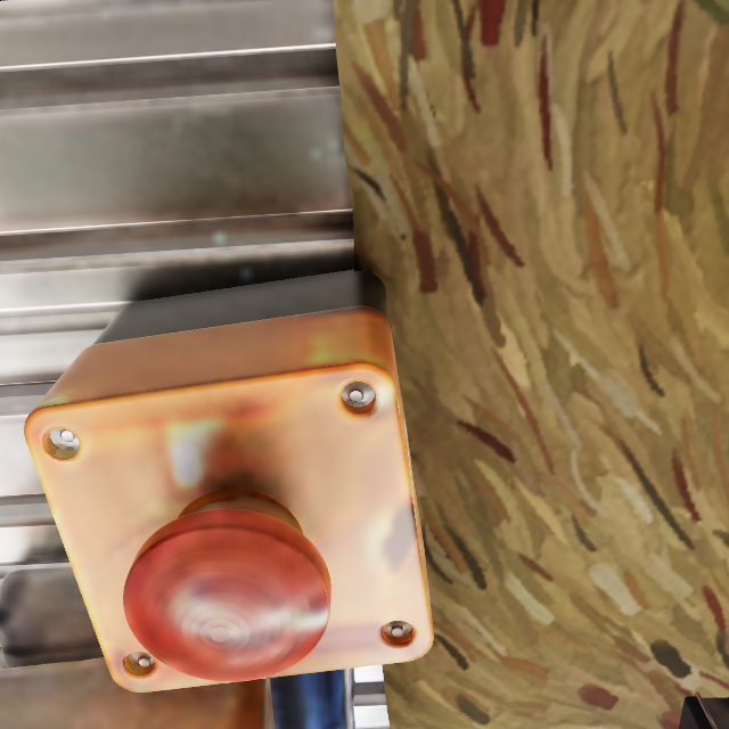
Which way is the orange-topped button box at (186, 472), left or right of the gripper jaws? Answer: Left
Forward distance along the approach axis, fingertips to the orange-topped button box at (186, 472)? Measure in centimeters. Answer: Roughly 3.9 cm
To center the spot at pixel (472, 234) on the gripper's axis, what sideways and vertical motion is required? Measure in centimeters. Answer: Right 3.4 cm, then up 4.0 cm
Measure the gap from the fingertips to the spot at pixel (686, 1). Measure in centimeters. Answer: Roughly 16.0 cm
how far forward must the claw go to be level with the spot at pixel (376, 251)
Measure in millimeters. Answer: Roughly 101 mm
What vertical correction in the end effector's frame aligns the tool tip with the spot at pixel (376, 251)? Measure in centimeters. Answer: Up 3.5 cm
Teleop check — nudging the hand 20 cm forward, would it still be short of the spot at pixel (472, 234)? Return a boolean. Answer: False
